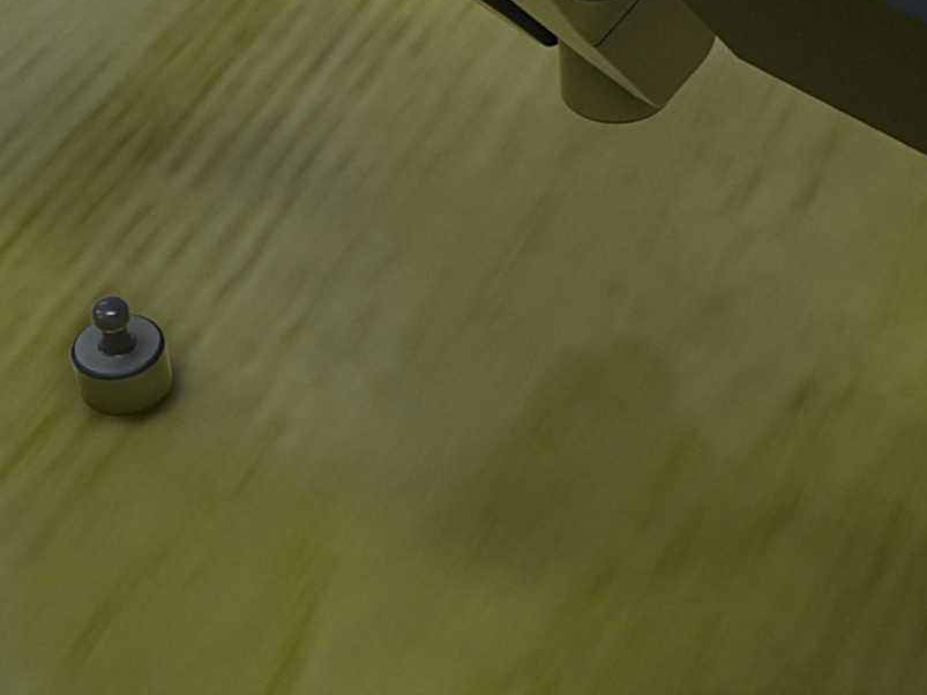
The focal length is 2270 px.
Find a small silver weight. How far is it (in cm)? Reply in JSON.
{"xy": [121, 379], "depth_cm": 27.4}
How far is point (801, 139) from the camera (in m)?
0.317
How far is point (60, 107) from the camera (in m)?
0.325
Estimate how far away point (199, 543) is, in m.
0.264
